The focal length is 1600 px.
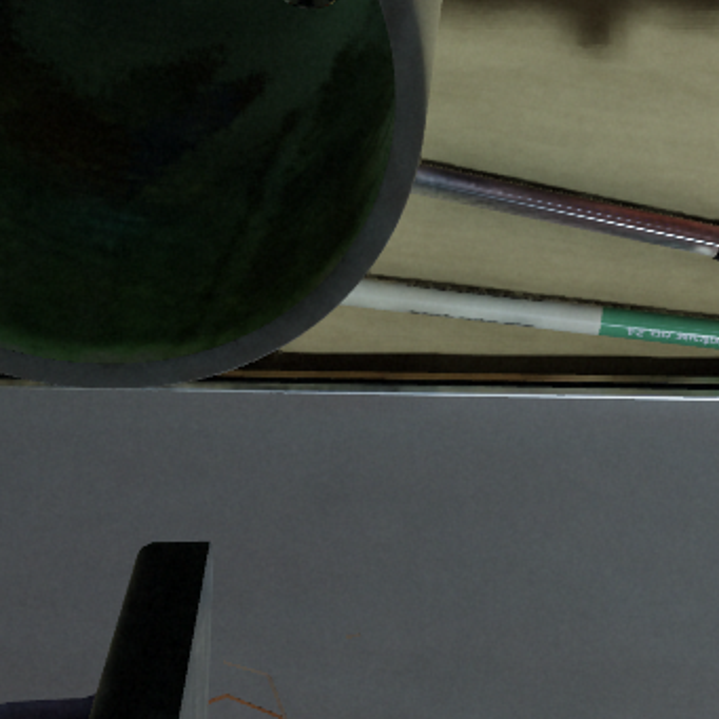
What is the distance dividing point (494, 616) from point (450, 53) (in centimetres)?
15.0

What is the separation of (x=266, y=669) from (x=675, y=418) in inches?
5.46

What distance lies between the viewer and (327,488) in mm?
390

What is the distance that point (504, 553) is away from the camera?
39.7cm

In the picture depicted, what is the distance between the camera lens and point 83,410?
0.384m

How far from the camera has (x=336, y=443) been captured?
1.250ft

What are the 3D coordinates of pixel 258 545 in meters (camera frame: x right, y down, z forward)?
(-0.026, 0.047, 0.405)

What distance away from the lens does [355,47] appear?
244 mm

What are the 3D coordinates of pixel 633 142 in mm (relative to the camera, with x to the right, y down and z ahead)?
(58, -46, 345)

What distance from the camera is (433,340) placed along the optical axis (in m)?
0.383

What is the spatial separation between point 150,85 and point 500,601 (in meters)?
0.196

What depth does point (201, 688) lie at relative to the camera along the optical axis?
146 millimetres

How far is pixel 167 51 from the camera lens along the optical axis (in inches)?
10.48

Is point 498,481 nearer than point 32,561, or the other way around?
point 498,481

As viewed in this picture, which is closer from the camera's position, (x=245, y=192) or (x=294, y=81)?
(x=245, y=192)

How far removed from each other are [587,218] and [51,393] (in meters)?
0.133

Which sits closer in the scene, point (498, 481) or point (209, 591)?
point (209, 591)
